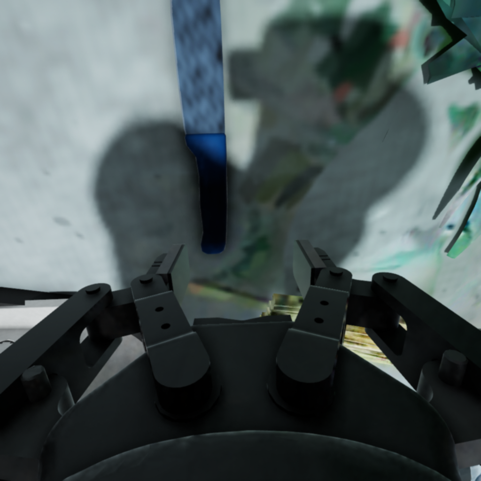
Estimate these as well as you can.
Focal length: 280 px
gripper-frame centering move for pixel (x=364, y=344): Right: 13.2 cm and down: 14.6 cm.
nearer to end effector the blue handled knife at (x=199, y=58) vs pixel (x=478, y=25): The blue handled knife.
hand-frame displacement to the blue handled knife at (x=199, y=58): Left: 2.4 cm, up: 10.6 cm and forward: 5.6 cm.
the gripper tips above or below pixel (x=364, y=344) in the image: Above.
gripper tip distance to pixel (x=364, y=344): 22.0 cm.
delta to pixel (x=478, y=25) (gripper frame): Right: 12.2 cm, up: 11.6 cm and forward: 3.3 cm.
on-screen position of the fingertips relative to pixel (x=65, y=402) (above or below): Above.
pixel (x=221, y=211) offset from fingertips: Left: 1.4 cm, up: 0.9 cm and forward: 6.8 cm.
